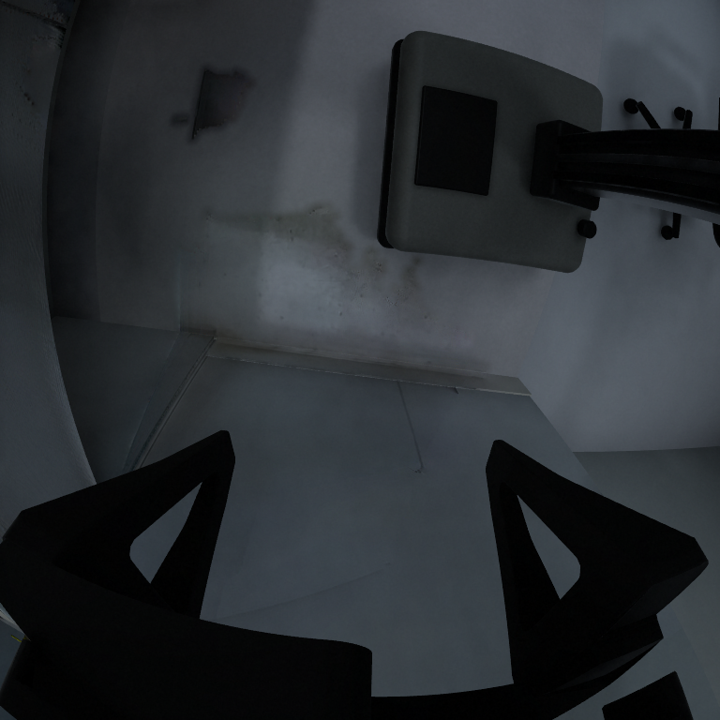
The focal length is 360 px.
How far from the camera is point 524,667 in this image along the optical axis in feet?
0.211

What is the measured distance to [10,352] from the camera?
204mm

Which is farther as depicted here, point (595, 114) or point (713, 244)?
point (713, 244)

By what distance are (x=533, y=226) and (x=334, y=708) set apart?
0.787m

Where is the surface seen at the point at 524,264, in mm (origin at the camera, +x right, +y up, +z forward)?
(360, 208, 705)

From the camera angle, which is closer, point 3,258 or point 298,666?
point 298,666

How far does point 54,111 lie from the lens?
55.8cm

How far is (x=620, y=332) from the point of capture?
39.85 inches

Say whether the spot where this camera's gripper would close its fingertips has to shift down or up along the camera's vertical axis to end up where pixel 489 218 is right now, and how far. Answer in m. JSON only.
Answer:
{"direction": "up", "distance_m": 0.311}

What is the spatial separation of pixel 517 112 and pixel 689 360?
1.379m

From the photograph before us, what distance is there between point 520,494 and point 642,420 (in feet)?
5.553

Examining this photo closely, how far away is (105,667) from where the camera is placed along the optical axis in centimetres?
2.6

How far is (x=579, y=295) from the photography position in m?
0.941

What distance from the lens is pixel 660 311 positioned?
985mm

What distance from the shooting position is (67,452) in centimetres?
30.0

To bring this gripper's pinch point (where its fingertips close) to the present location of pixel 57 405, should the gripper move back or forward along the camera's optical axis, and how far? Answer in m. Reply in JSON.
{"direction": "forward", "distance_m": 0.167}

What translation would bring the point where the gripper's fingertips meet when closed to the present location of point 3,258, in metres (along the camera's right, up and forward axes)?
(-0.290, 0.114, 0.061)

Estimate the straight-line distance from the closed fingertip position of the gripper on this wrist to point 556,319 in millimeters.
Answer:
1058

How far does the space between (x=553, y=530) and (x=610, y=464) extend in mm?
1580

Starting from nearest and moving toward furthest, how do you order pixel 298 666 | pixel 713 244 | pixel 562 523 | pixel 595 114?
1. pixel 298 666
2. pixel 562 523
3. pixel 595 114
4. pixel 713 244

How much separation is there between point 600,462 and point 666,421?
50.1cm

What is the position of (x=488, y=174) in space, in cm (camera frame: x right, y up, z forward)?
(24.7, 35.5, 59.0)

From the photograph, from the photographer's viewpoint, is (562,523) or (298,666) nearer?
(298,666)

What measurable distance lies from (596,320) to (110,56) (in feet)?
5.386

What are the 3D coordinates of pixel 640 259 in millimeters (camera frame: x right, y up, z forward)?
(926, 333, 889)

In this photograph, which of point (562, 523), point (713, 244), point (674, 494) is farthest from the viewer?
point (674, 494)

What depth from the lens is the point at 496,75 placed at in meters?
0.498
